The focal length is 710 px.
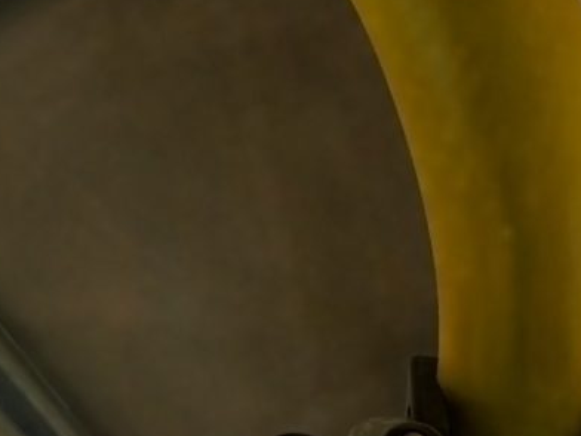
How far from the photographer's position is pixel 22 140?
19.1 centimetres

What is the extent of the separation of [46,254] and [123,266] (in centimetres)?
2.1

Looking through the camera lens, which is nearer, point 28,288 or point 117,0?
point 117,0

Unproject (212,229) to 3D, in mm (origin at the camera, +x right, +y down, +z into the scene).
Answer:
(-20, 3, 189)

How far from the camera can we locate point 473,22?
110 mm

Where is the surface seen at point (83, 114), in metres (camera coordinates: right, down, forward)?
(-0.052, -0.026, 0.187)

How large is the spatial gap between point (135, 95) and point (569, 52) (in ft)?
0.360

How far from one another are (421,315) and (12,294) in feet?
0.366

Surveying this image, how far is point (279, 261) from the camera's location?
0.188m

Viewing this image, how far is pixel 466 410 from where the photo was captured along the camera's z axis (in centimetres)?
13.6

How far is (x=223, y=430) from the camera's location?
0.201 m

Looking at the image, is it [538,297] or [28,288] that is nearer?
[538,297]

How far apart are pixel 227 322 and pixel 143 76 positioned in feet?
0.220

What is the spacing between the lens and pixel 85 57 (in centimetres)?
18.4

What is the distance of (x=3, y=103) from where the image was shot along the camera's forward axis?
18.9cm

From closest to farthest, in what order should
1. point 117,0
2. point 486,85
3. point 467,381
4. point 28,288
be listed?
point 486,85
point 467,381
point 117,0
point 28,288

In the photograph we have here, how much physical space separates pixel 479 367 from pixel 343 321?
0.063 metres

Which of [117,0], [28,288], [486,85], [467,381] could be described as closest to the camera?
[486,85]

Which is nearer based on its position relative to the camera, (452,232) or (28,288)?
(452,232)

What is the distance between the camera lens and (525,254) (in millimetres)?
117

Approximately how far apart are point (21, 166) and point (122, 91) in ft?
0.112

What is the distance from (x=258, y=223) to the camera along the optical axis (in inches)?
7.35

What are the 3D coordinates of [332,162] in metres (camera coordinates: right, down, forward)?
(0.011, -0.014, 0.180)
